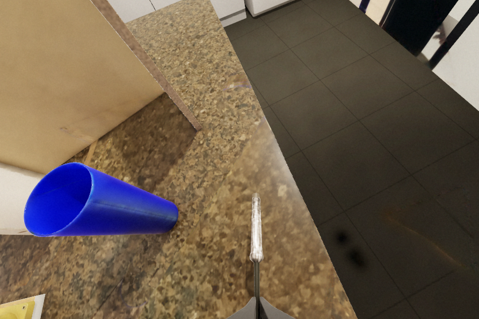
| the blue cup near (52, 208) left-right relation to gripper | Left. |
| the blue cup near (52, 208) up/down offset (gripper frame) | 0.081 metres up. |
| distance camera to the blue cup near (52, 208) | 0.180 metres. |
